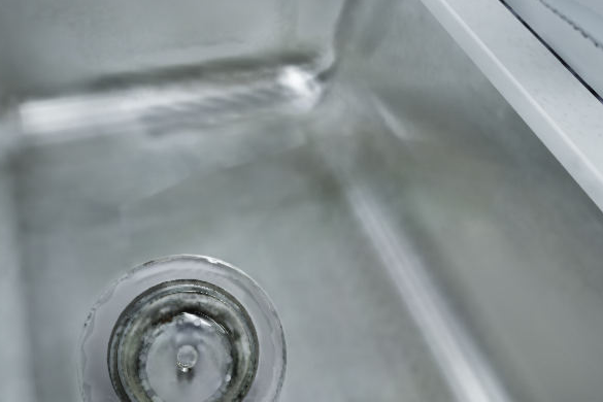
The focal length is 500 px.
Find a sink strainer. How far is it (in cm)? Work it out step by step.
Position in the image: (174, 362)
Edges: (117, 344), (254, 344)
Apparent size = 254 - 117 = 137 px
Real size ≈ 7.9 cm
Depth = focal length × real size / apparent size = 500 × 7.9 / 137 = 28.8 cm
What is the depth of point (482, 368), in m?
0.29
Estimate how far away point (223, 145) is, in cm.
37.5
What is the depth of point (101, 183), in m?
0.34
